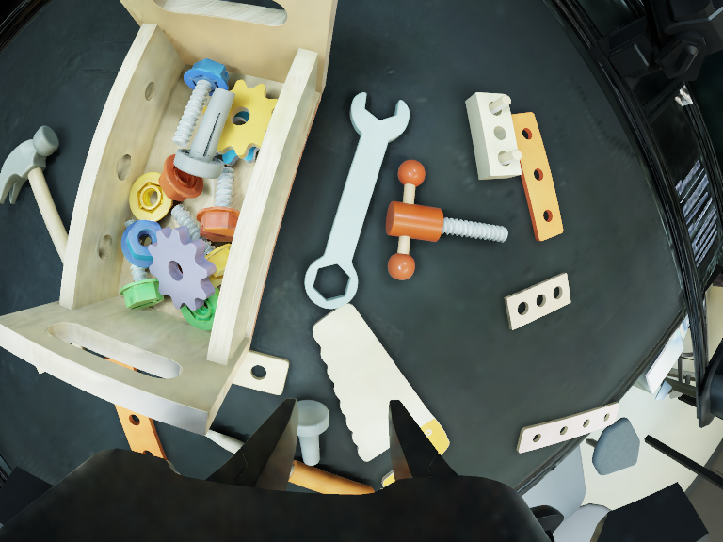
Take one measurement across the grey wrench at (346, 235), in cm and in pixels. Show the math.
True size ~ 14.1 cm
Edges: (327, 308), (377, 119)
Size in the image = sqrt((377 - 327)**2 + (308 - 119)**2) = 196 px
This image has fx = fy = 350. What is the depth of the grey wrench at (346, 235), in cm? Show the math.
Depth = focal length * true size / size in the image = 350 * 14.1 / 196 = 25.2 cm
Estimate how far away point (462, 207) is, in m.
0.262
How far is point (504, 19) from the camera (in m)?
0.252
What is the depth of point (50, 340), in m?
0.115
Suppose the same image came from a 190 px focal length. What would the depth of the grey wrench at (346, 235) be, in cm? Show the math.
Depth = focal length * true size / size in the image = 190 * 14.1 / 196 = 13.7 cm
